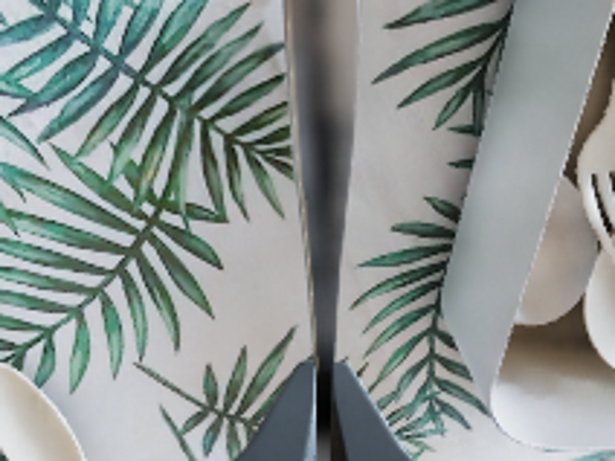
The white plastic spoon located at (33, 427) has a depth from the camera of 25 cm.
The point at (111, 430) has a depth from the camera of 27 cm.
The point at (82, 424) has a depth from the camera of 26 cm.
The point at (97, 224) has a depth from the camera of 22 cm.
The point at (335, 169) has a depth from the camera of 9 cm.
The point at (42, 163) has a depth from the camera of 21 cm.
